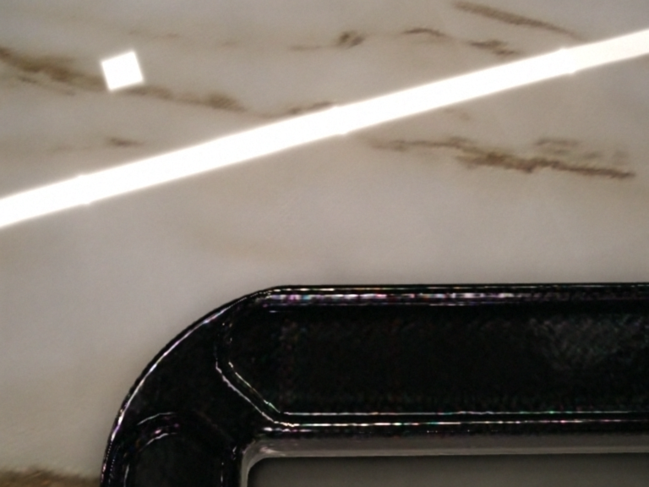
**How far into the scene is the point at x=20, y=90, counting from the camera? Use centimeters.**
26.7 cm

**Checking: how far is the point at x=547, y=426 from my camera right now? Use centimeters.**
19.5 cm

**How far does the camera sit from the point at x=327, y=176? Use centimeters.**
25.2 cm

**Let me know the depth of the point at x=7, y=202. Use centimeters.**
24.7 cm

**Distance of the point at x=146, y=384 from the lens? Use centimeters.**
19.9 cm

